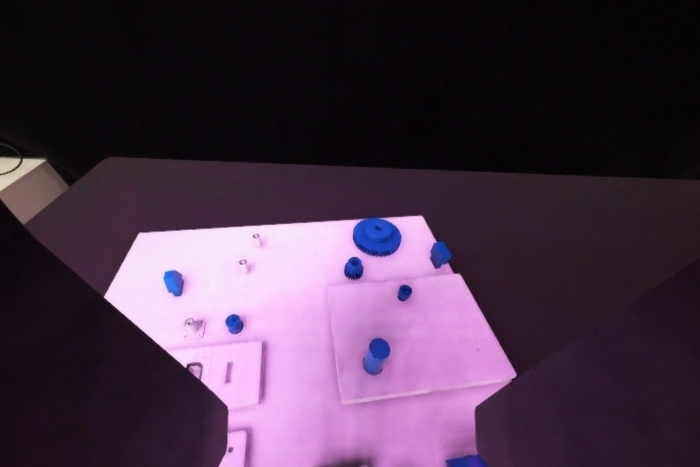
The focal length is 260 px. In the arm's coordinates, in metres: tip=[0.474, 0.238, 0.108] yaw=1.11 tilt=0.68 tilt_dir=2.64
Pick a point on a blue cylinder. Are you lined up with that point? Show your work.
Blue cylinder: at (375, 352)
Where the gripper would land if lowered vertically: (332, 459)
Error right in the picture ≈ 0.030 m
Error up in the picture ≈ 0.057 m
Picture right, in the arm's axes = (cos(yaw), sin(yaw)) = (cos(1.11), sin(1.11)) = (0.445, 0.896)
Picture up, in the arm's axes = (-sin(yaw), cos(yaw)) = (-0.896, 0.445)
Move = error right × picture right + error up × picture up = 0.030 × (0.445, 0.896) + 0.057 × (-0.896, 0.445) = (-0.038, 0.052) m
Goal = tip + move = (0.474, 0.238) + (-0.038, 0.052) = (0.436, 0.290) m
Distance to move = √((-0.038)² + 0.052²) = 0.064 m
Lined up (within 0.02 m)? 0.064 ≥ 0.02, so no
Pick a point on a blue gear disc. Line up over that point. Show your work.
Blue gear disc: at (366, 240)
Where the gripper would land if lowered vertically: (332, 459)
Error right in the picture ≈ 0.041 m
Error up in the picture ≈ 0.206 m
Picture right, in the arm's axes = (cos(yaw), sin(yaw)) = (cos(1.11), sin(1.11)) = (0.445, 0.896)
Picture up, in the arm's axes = (-sin(yaw), cos(yaw)) = (-0.896, 0.445)
Move = error right × picture right + error up × picture up = 0.041 × (0.445, 0.896) + 0.206 × (-0.896, 0.445) = (-0.166, 0.128) m
Goal = tip + move = (0.474, 0.238) + (-0.166, 0.128) = (0.308, 0.366) m
Distance to move = √((-0.166)² + 0.128²) = 0.210 m
Lined up to begin with (within 0.02 m)? 0.210 ≥ 0.02, so no
